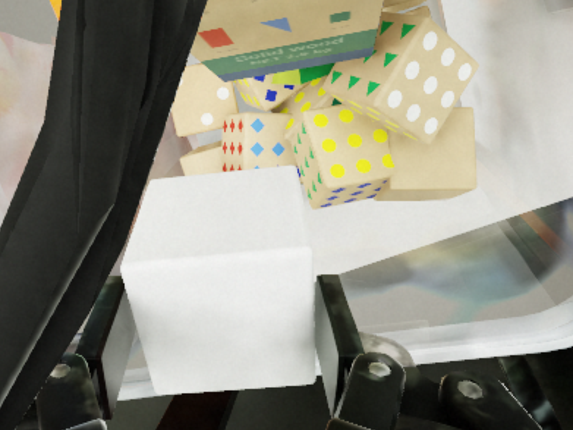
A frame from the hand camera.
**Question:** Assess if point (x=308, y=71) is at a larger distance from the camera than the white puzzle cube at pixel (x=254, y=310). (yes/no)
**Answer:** Yes

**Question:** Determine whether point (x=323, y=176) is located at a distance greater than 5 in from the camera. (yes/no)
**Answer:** Yes

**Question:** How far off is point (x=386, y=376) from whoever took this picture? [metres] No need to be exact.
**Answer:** It's roughly 0.12 m from the lens.

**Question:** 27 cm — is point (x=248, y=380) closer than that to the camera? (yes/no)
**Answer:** Yes

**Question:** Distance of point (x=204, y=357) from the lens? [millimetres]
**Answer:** I'd estimate 158 mm.

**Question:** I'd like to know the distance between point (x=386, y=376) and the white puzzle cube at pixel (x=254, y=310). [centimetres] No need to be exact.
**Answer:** roughly 5 cm

